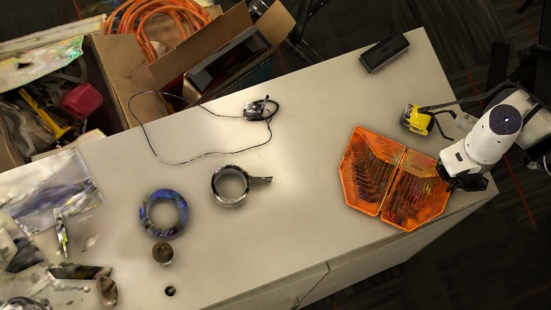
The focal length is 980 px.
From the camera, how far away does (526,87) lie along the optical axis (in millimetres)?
3058

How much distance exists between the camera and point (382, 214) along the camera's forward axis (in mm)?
2307

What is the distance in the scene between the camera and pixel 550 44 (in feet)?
8.680

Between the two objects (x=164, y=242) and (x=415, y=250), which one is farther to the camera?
(x=415, y=250)

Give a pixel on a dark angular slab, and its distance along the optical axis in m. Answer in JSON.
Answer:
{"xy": [84, 274], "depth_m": 2.224}

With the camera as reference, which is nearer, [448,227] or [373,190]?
[373,190]

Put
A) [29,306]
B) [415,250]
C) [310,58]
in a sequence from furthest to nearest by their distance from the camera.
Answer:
[310,58]
[415,250]
[29,306]

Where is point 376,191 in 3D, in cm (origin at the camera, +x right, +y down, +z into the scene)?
(23.8, 8.6, 232.5)

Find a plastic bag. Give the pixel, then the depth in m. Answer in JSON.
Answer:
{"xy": [26, 185], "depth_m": 2.266}

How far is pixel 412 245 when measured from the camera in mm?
2747

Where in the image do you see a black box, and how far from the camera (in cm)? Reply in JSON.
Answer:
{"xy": [393, 46], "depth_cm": 241.1}

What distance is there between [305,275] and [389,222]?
23.1 centimetres

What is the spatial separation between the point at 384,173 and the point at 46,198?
0.790 m

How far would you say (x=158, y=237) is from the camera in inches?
88.92

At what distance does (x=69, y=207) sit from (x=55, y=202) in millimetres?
33

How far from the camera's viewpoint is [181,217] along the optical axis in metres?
2.258

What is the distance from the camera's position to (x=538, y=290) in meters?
3.406

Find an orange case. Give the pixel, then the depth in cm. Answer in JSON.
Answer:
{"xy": [359, 165], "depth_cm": 233.7}

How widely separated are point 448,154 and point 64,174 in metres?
0.879

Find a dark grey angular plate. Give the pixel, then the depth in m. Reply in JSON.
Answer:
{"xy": [30, 252], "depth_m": 2.227}

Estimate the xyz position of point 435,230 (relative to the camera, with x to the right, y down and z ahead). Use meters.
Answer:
(0.425, 0.201, 2.617)

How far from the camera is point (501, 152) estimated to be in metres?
2.083
